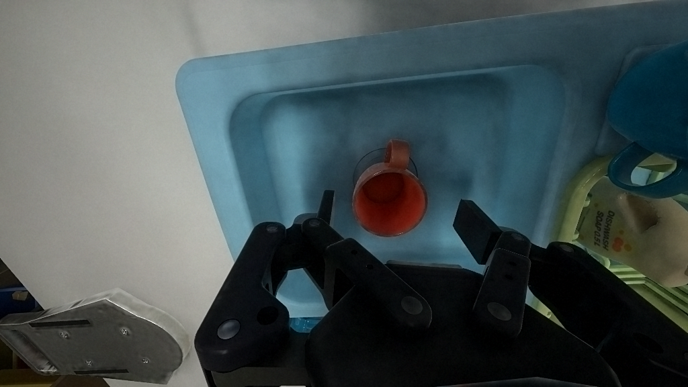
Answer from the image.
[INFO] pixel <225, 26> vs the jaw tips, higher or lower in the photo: higher
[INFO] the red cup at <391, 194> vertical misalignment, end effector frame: down: 23 mm
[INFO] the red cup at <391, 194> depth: 226 mm
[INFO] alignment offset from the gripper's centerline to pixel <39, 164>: left: 377 mm, then down: 12 mm
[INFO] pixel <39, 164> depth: 268 mm
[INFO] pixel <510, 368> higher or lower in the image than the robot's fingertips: lower
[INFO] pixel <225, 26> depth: 208 mm
